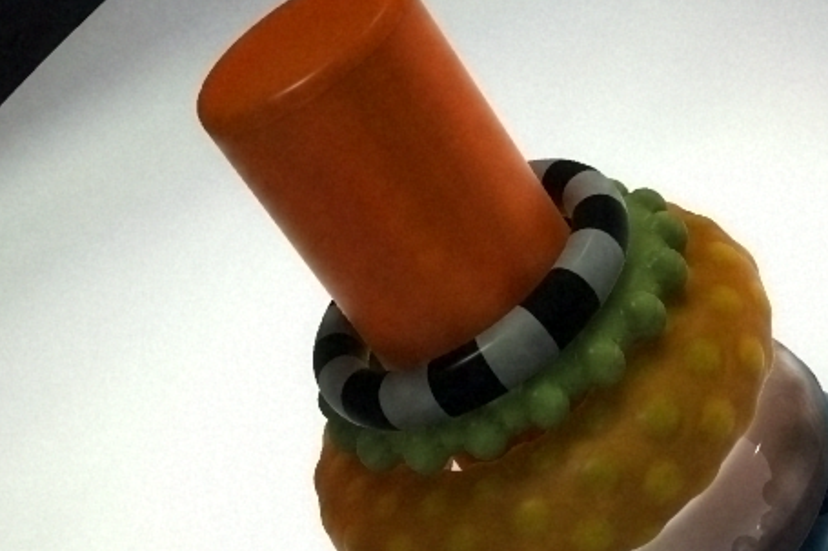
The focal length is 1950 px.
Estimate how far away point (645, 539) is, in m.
0.304
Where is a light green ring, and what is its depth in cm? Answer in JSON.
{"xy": [623, 322], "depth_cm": 30.4}
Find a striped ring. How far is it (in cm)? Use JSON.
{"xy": [457, 373], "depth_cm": 29.9}
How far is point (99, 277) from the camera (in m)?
0.792
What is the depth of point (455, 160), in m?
0.297
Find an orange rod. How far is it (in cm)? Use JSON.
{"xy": [357, 122], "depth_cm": 28.8}
